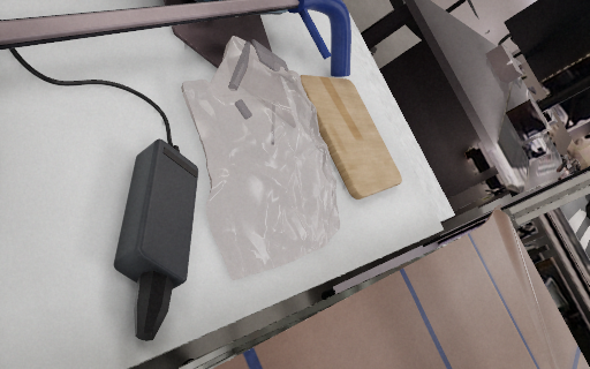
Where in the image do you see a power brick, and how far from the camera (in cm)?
[148, 219], 37.0 cm

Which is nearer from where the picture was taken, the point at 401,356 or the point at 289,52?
the point at 401,356

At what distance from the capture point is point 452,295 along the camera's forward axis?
581mm

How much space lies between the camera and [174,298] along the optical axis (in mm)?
396

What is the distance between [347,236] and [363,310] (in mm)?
210

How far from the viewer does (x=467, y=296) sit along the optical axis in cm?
61.3

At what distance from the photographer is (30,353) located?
0.300 meters

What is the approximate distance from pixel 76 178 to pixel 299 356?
7.50 inches

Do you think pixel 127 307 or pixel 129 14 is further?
pixel 129 14

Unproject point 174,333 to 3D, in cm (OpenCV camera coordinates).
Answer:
(-8.2, 10.2, 38.1)

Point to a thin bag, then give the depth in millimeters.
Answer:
(258,121), 502 millimeters

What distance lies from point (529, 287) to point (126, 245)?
2.117 feet

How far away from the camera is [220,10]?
21.55 inches

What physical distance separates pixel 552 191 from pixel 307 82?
0.437 metres

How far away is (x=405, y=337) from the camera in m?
0.461

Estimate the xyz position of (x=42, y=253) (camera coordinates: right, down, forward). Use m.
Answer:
(-0.151, 0.041, 0.333)

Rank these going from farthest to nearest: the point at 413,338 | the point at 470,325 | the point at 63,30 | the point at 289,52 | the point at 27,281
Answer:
the point at 289,52
the point at 470,325
the point at 413,338
the point at 63,30
the point at 27,281

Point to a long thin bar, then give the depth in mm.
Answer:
[134,17], 444 mm

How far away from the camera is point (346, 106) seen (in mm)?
787

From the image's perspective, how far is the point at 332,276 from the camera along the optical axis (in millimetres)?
572
